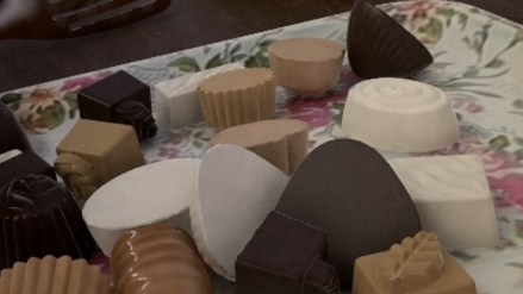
> Give your best guess for how wide the light brown chocolate seen at (306,75) is.
0.025 m
> Estimate depth: the light brown chocolate seen at (306,75).
0.289 m
